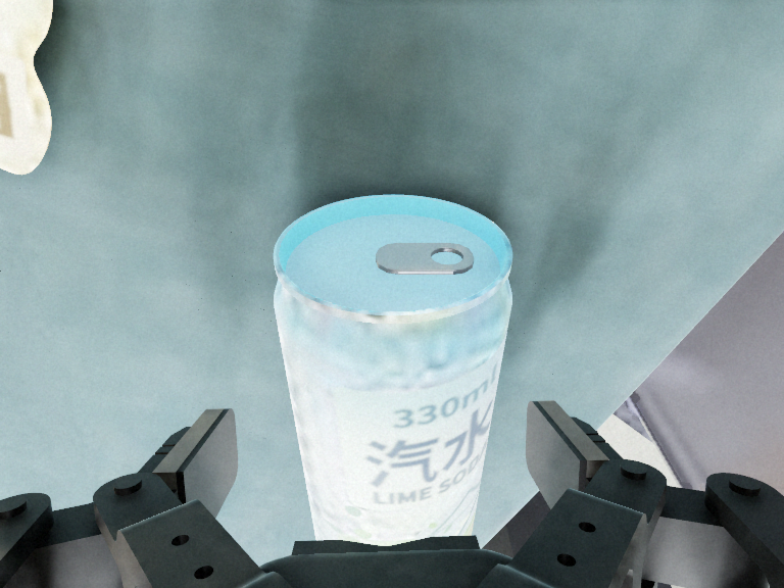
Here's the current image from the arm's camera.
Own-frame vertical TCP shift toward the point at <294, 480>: Down.
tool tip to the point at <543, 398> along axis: 3.0 centimetres.
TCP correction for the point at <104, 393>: Left 9.6 centimetres and up 0.2 centimetres.
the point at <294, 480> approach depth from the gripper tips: 4.8 centimetres.
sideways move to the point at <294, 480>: Left 3.6 centimetres.
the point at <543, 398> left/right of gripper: Right.
